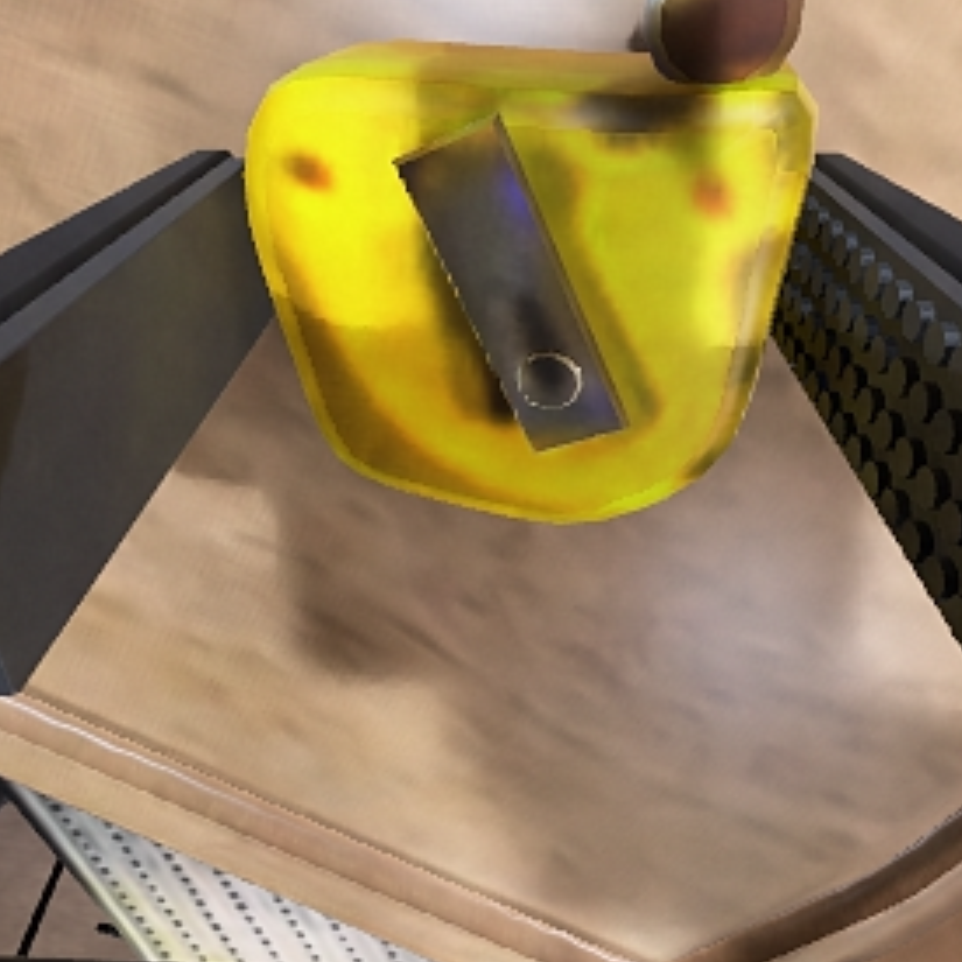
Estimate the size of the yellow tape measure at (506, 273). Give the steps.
Actual size: about 5.8 cm
Edge pixels: (287, 343), (811, 177)
Apparent size = sqrt((811 - 287)^2 + (343 - 177)^2) = 550 px
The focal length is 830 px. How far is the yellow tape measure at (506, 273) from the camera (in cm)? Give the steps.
Distance from the camera = focal length * actual size / apparent size = 830 * 5.8 / 550 = 8.8 cm
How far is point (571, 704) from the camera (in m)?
0.147
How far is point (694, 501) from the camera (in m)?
0.132
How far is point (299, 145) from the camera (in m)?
0.084
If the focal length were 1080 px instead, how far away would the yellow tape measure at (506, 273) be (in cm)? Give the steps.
Distance from the camera = focal length * actual size / apparent size = 1080 * 5.8 / 550 = 11.4 cm
